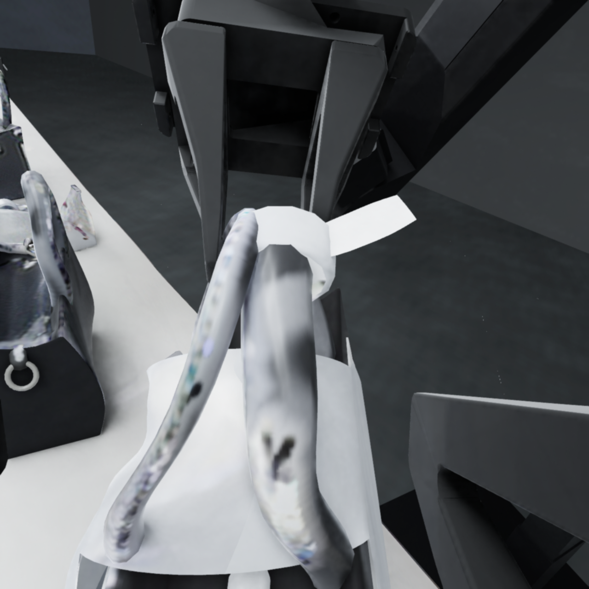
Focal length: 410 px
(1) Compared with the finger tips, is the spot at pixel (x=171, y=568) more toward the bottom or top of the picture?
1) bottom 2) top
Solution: 1
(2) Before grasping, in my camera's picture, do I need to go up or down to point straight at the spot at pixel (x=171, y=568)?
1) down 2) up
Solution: 1
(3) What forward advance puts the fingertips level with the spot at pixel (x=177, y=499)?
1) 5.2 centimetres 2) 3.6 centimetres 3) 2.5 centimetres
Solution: 2
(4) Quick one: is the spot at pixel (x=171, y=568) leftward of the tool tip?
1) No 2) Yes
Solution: 2
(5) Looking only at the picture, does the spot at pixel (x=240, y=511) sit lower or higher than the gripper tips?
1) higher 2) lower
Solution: 2
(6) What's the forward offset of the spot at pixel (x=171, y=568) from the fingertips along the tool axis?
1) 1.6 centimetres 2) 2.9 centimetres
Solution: 2
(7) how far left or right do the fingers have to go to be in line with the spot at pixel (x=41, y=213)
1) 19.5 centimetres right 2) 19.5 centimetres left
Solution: 2
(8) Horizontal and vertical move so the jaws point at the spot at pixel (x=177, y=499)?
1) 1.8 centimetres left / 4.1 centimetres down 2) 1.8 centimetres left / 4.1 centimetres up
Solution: 1
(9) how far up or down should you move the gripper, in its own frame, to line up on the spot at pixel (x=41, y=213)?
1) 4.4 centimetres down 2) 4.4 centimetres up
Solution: 2
